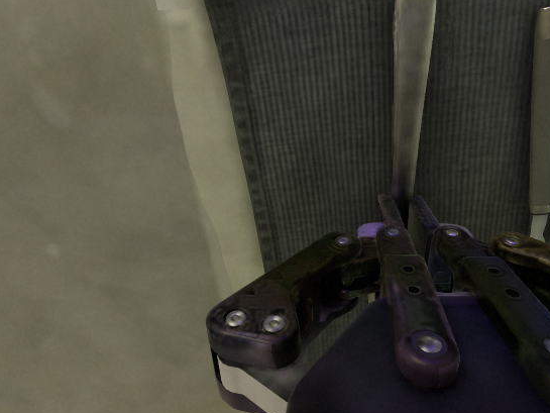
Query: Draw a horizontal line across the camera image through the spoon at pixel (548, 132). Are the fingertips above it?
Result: No.
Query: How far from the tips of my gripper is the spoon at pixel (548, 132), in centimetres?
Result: 7.8 cm away.
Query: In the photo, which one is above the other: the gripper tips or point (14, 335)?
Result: The gripper tips appear above point (14, 335) in the photo.
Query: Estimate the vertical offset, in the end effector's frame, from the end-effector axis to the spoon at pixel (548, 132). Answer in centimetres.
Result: You'd move 3.9 cm up.
